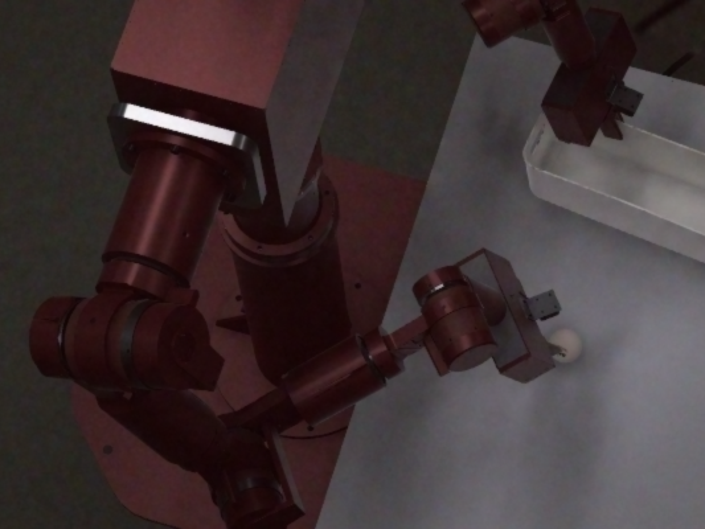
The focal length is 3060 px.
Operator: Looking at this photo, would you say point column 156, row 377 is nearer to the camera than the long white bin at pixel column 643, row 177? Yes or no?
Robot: yes
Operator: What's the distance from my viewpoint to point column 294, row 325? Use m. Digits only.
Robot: 3.81
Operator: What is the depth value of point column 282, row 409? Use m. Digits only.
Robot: 3.33
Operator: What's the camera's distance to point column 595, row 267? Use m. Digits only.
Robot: 3.68
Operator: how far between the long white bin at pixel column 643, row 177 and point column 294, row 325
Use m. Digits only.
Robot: 0.48
